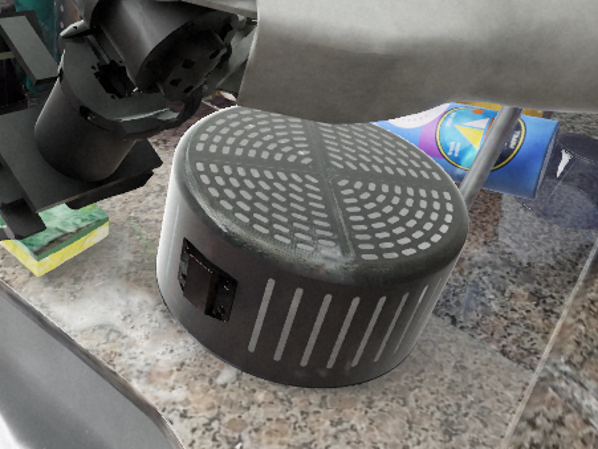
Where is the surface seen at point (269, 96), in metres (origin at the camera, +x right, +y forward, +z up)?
(-0.016, 0.319, 0.068)

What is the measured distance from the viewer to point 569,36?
300mm

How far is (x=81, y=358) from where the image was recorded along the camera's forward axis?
0.373 metres

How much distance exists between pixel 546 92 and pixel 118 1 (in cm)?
21.9

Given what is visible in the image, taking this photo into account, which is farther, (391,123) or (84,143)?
(391,123)

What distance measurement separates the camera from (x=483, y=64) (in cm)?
29.9

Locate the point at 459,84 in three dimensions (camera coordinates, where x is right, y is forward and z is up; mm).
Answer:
(80, 314, 71)

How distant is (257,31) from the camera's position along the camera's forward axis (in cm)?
26.3

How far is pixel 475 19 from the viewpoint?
282mm

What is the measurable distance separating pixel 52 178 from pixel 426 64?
0.223 metres

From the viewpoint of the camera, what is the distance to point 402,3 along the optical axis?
27.2 centimetres

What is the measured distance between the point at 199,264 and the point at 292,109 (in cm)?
10.5

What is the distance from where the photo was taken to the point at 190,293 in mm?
368

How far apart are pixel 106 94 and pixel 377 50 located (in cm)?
14.9

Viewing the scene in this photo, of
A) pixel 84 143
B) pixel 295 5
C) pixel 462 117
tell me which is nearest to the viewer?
pixel 295 5

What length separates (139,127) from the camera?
321 mm

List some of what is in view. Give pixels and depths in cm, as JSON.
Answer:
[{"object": "black perforated basket", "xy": [244, 261], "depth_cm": 33.8}]

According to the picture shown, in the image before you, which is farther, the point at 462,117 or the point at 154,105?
the point at 462,117
